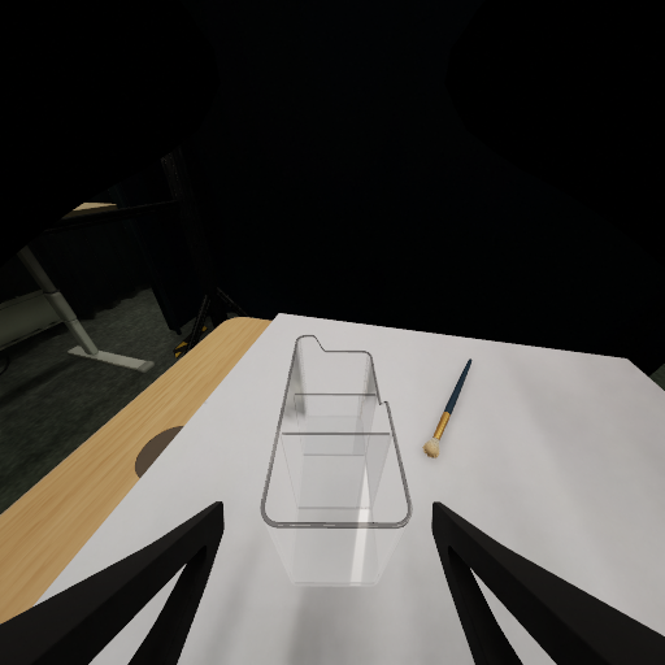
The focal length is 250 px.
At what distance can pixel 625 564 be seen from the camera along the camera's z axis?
16.0 cm

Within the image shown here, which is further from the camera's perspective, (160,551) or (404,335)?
(404,335)

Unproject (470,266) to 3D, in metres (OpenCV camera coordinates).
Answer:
(0.586, -0.278, 1.055)

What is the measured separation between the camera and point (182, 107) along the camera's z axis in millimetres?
13

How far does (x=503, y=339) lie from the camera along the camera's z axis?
1.243 metres

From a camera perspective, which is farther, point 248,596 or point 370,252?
point 370,252

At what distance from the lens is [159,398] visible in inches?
11.74

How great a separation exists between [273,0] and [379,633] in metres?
1.358

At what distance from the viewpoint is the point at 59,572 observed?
171 mm

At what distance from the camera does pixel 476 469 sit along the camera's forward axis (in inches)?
8.24

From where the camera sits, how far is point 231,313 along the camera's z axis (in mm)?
1704

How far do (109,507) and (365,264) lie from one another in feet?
3.815

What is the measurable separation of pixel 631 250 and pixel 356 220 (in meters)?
1.028

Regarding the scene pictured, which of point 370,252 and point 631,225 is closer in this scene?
point 631,225

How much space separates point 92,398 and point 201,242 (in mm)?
834

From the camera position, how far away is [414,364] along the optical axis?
0.319 m

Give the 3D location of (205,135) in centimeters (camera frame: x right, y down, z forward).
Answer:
(-54.7, -85.0, 107.6)
